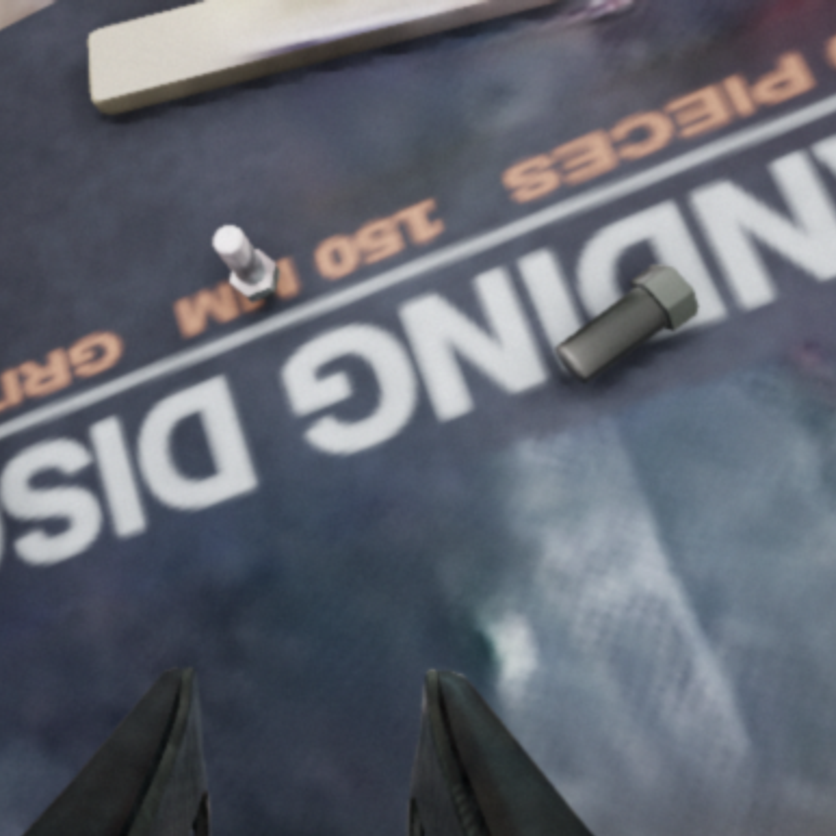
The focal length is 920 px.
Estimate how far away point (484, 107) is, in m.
0.184
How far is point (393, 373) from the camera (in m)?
0.177
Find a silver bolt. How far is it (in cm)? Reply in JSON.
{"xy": [258, 273], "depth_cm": 17.8}
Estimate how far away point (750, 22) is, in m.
0.174
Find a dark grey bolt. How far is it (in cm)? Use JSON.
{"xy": [661, 297], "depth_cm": 15.8}
